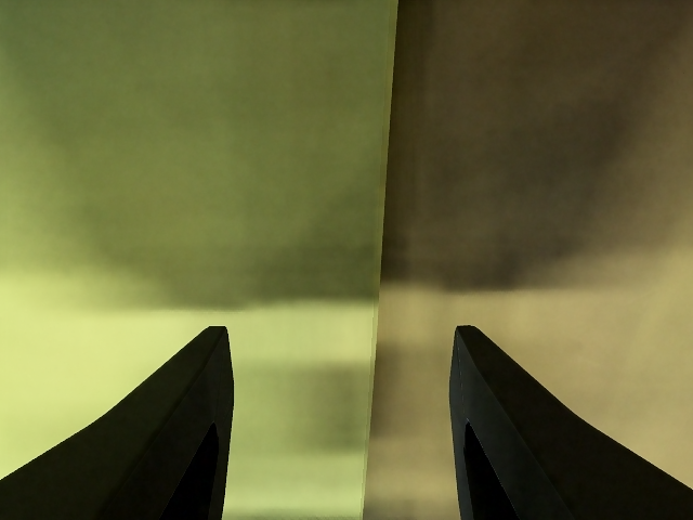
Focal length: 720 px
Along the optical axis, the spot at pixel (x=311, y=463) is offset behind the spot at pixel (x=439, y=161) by 79 mm.
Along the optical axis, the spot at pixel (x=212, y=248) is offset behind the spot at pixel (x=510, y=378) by 24 mm.
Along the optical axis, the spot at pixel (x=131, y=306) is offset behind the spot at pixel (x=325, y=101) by 36 mm.
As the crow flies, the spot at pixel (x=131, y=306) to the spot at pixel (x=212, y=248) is 23 mm.
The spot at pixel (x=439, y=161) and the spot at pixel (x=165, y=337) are 62 mm apart.
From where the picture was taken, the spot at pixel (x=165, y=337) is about 131 mm away.
